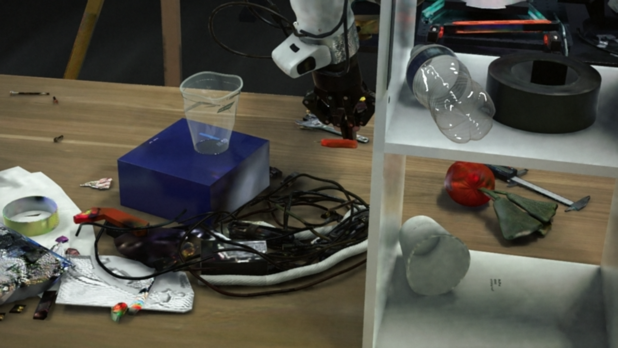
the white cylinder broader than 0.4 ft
no
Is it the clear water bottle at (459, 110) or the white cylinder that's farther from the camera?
the white cylinder
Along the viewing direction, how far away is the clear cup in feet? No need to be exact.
~5 ft
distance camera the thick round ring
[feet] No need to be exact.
~4 ft
